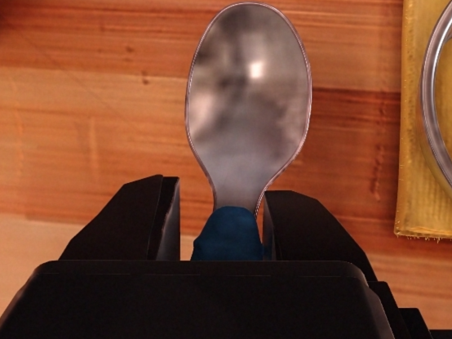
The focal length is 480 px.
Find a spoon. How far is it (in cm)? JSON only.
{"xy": [267, 69], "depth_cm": 12.1}
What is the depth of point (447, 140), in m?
0.167
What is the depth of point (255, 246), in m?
0.105
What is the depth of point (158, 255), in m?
0.079
